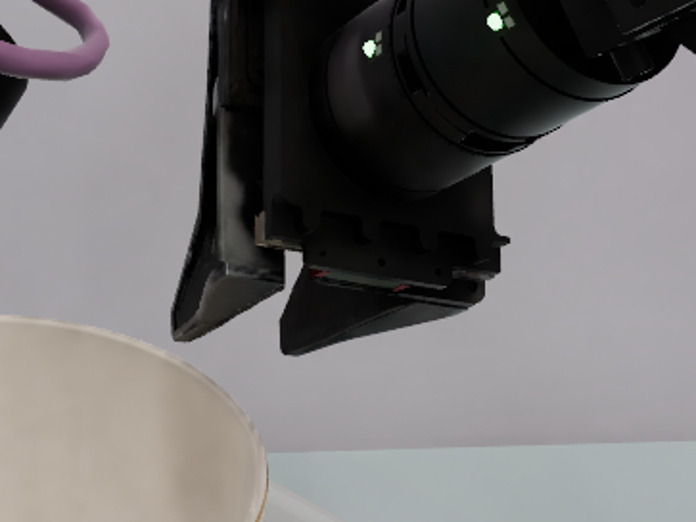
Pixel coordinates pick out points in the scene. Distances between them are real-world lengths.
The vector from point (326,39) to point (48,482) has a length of 8.6 inches.
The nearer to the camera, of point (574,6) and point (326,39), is point (574,6).
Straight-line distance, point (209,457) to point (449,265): 5.2 inches.
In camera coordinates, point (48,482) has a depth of 28.5 inches.
